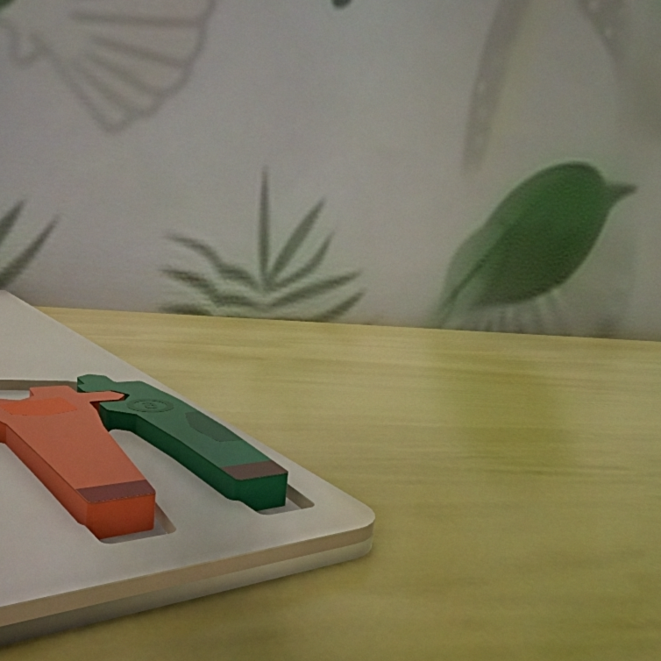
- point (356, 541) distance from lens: 141 mm
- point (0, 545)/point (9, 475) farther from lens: point (9, 475)
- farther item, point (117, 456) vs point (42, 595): point (117, 456)
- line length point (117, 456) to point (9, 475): 20 mm
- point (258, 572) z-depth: 129 mm
